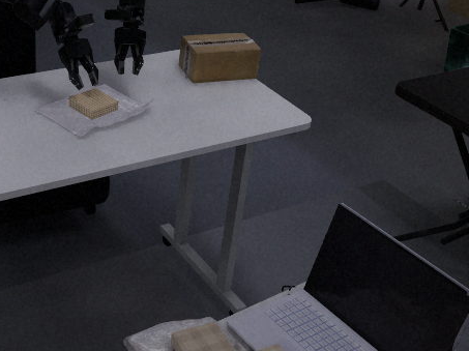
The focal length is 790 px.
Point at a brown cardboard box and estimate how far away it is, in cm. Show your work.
Pixel: (202, 63)
Opposite edges: (179, 59), (260, 55)
Size in pixels = √((260 - 179)² + (59 - 55)²) = 81 px
Real size ≈ 26.1 cm
Depth = focal length × real size / size in pixels = 790 × 26.1 / 81 = 254.6 cm
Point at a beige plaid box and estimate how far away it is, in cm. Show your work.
Pixel: (84, 105)
Opposite edges: (75, 110), (112, 97)
Size in pixels = √((112 - 75)² + (110 - 97)²) = 39 px
Real size ≈ 11.2 cm
Depth = focal length × real size / size in pixels = 790 × 11.2 / 39 = 226.9 cm
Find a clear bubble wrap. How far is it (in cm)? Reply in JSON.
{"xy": [69, 116], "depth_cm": 221.7}
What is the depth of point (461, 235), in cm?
297.3
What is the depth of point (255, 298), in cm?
282.2
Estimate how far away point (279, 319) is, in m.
1.688
